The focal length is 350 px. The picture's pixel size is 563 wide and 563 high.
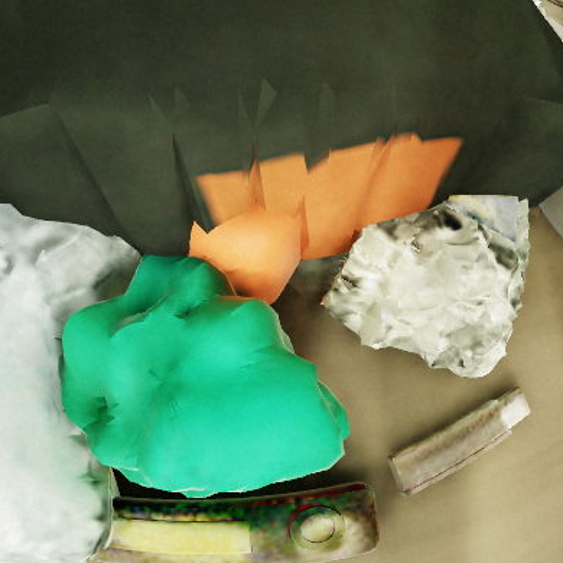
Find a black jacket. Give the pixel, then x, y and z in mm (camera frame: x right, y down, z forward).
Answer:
(224, 29), at (-10, -45, 50)

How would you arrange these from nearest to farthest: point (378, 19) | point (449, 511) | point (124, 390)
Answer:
1. point (378, 19)
2. point (124, 390)
3. point (449, 511)

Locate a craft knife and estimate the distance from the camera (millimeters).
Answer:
[276, 539], 85 millimeters

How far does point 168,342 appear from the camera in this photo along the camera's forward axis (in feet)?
0.267

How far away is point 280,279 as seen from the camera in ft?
0.359

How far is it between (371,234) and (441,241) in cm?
2.4

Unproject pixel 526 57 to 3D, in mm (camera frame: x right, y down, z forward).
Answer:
(65, -54, 61)

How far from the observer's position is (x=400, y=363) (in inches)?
4.72

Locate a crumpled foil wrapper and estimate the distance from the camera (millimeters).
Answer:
(426, 266), 109 millimeters

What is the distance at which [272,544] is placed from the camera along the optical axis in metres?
0.084

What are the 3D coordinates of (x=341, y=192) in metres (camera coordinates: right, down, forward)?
(0.016, -0.023, 0.089)

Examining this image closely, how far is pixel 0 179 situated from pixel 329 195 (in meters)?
0.084

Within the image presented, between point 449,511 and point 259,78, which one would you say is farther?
point 449,511

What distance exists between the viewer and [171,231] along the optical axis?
85mm

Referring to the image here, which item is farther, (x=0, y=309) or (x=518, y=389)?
(x=518, y=389)

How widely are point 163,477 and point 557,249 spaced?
0.185m

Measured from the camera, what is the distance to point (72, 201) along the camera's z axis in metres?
0.073

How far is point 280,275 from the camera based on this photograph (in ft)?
0.350

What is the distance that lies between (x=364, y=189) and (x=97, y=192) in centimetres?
6.9

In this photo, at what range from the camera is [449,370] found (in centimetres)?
11.8
